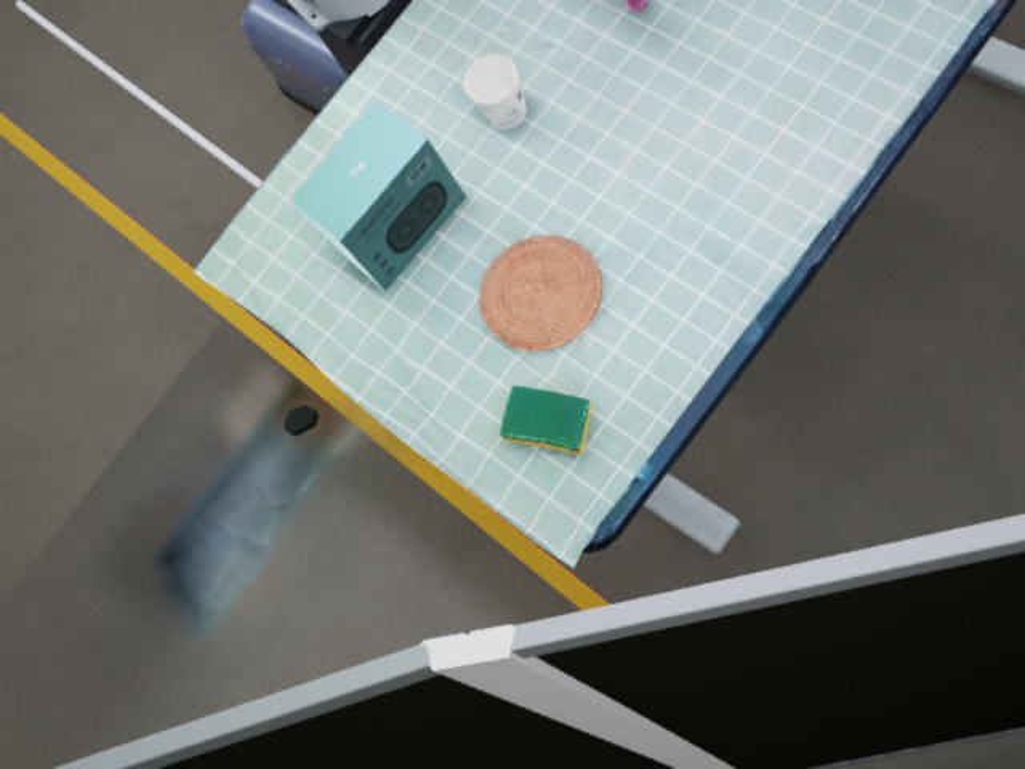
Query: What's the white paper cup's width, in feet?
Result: 0.3
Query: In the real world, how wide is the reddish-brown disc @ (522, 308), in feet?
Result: 0.5
